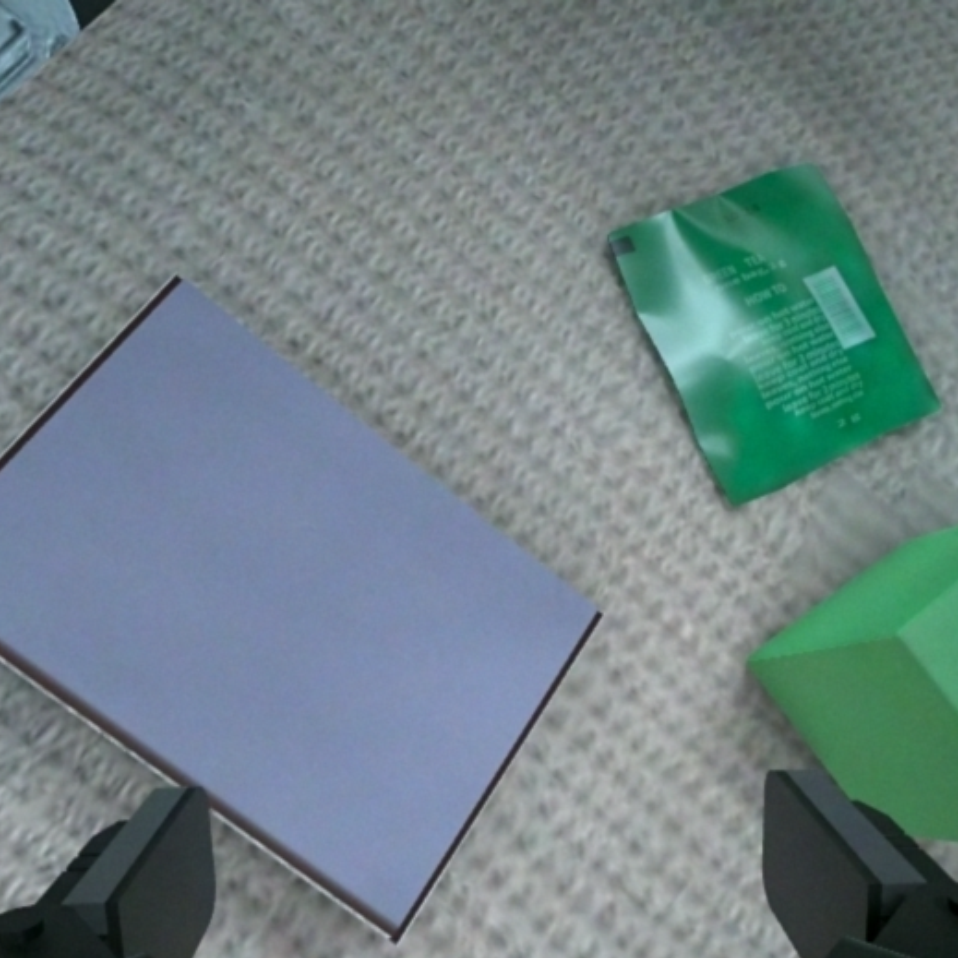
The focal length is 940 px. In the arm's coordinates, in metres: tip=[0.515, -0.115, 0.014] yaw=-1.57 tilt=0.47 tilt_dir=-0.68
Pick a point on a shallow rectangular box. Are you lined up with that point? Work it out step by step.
Shallow rectangular box: pixel (318, 560)
Where the gripper would land: (396, 799)
Error right in the picture ≈ -0.017 m
Error up in the picture ≈ 0.054 m
Picture right, in the arm's axes = (cos(yaw), sin(yaw)) = (cos(-1.57), sin(-1.57)) = (0.001, -1.000)
Picture up, in the arm's axes = (-sin(yaw), cos(yaw)) = (1.000, 0.001)
Move = error right * picture right + error up * picture up = -0.017 * (0.001, -1.000) + 0.054 * (1.000, 0.001) = (0.054, 0.017) m
New position = tip + move = (0.515, -0.115) + (0.054, 0.017) = (0.569, -0.098) m
Distance to move = sqrt(0.054^2 + 0.017^2) = 0.057 m
Lined up (within 0.02 m)? 0.057 >= 0.02, so no
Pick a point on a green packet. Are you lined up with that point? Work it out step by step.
Green packet: pixel (757, 351)
Where the gripper would land: (396, 799)
Error right in the picture ≈ 0.127 m
Error up in the picture ≈ 0.132 m
Picture right, in the arm's axes = (cos(yaw), sin(yaw)) = (cos(-1.57), sin(-1.57)) = (0.001, -1.000)
Picture up, in the arm's axes = (-sin(yaw), cos(yaw)) = (1.000, 0.001)
Move = error right * picture right + error up * picture up = 0.127 * (0.001, -1.000) + 0.132 * (1.000, 0.001) = (0.132, -0.127) m
New position = tip + move = (0.515, -0.115) + (0.132, -0.127) = (0.647, -0.242) m
Distance to move = sqrt(0.132^2 + (-0.127)^2) = 0.183 m
Lined up (within 0.02 m)? 0.183 >= 0.02, so no
